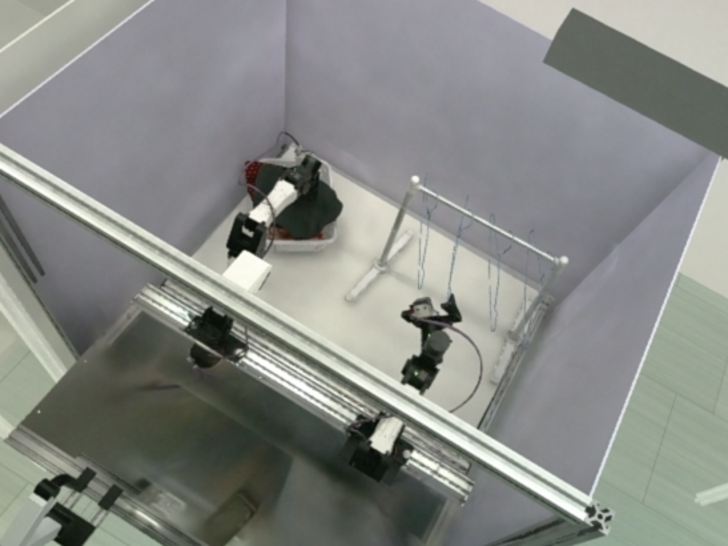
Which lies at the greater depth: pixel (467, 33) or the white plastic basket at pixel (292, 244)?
white plastic basket at pixel (292, 244)

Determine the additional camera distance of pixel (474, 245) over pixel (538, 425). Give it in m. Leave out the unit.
0.76

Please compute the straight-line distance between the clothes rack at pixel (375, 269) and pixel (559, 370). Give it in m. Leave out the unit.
0.76

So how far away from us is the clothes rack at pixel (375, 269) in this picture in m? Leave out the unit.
2.27

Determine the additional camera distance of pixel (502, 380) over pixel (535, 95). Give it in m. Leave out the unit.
0.41

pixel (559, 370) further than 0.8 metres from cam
Yep.

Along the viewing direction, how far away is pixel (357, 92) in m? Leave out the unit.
2.13

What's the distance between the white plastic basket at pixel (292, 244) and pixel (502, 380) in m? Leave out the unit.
0.84

